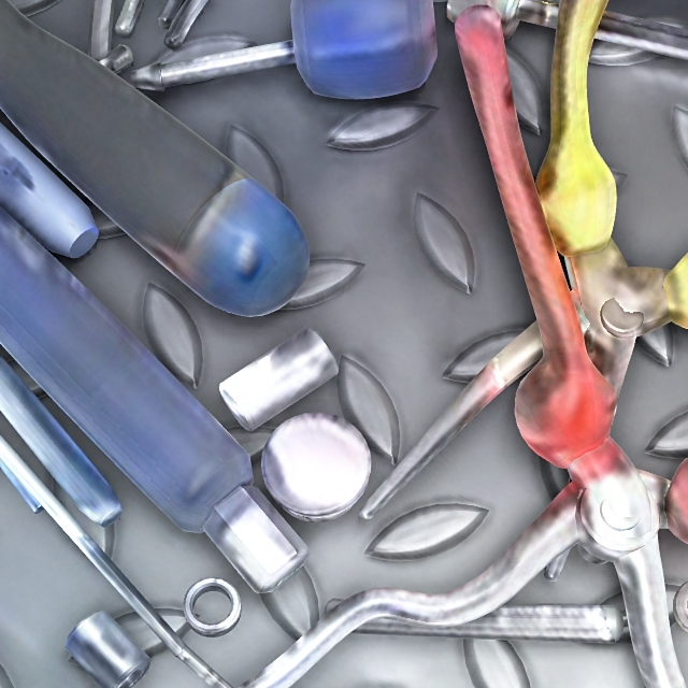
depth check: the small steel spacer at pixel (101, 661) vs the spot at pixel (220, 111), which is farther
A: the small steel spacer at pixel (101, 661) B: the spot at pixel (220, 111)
B

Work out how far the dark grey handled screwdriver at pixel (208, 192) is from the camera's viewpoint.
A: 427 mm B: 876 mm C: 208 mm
A

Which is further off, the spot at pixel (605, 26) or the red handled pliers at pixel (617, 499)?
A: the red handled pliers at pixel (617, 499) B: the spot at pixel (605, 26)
B

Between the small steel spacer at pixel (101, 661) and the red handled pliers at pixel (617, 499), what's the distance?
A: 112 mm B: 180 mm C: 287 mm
A

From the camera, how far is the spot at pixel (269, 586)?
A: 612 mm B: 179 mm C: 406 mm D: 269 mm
C

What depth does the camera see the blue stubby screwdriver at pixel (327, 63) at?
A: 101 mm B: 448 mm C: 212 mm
B

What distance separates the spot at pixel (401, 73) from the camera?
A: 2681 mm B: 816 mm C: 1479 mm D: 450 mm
D

